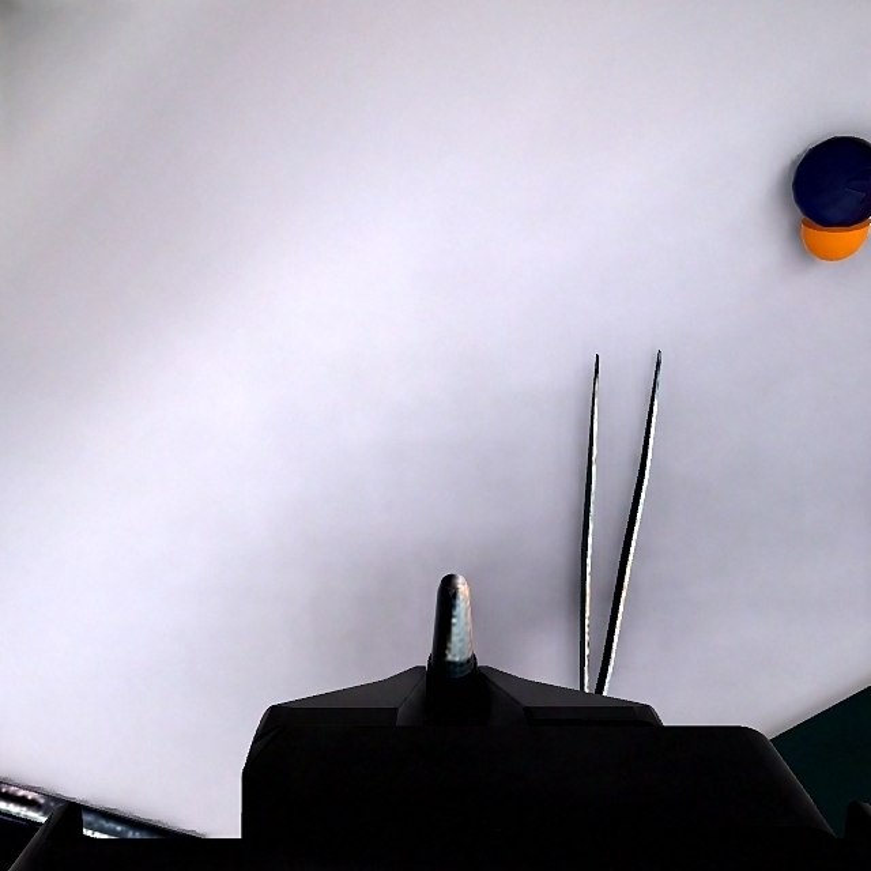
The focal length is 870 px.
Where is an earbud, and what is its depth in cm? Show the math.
Pixel: (828, 204)
Edge pixels: (831, 137), (831, 260)
Apparent size = 260 − 137 = 123 px
Real size ≈ 2.2 cm
Depth = focal length × real size ÷ apparent size = 870 × 2.2 ÷ 123 = 15.6 cm
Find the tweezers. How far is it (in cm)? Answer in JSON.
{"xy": [634, 523], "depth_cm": 19.6}
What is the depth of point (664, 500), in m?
0.198
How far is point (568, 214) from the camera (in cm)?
16.4
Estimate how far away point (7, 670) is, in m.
0.223
